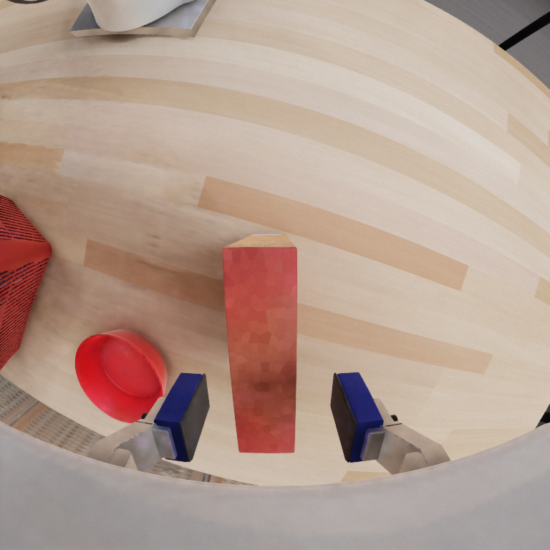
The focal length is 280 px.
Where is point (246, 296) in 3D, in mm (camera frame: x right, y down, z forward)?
(-13, 10, 131)

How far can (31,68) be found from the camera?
23.3 cm

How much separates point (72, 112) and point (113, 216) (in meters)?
0.161

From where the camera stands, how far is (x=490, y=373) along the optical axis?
323mm

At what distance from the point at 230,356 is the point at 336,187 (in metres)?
0.211

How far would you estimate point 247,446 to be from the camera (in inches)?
5.82

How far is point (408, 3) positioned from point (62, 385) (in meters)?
0.740

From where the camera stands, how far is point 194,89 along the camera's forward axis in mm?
256

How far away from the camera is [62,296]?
29.7cm

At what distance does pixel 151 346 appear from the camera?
29.3 cm

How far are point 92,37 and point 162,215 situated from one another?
29.8cm

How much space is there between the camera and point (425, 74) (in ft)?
0.821

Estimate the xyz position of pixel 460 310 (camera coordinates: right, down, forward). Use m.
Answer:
(0.234, 0.045, 0.303)

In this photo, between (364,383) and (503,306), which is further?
(503,306)

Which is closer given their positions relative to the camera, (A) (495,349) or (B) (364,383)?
(B) (364,383)

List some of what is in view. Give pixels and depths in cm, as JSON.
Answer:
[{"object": "red bowl", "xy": [123, 379], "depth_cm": 31.4}]

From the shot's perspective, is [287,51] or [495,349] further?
[495,349]

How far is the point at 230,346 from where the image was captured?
135mm
